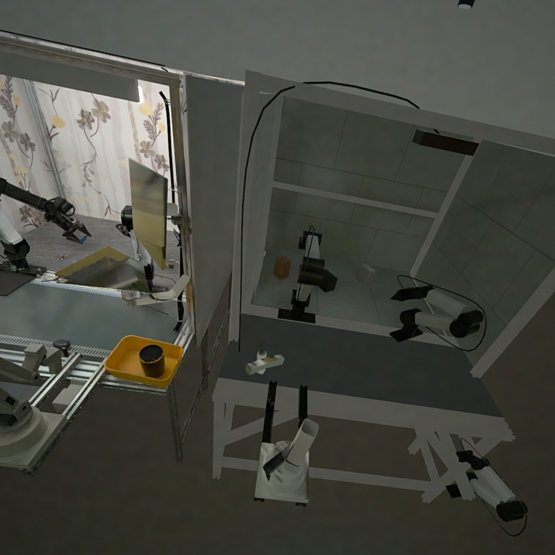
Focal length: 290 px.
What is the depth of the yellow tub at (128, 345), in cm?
101.9
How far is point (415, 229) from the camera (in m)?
2.027
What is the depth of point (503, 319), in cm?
130.4
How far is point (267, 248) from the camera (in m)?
2.102
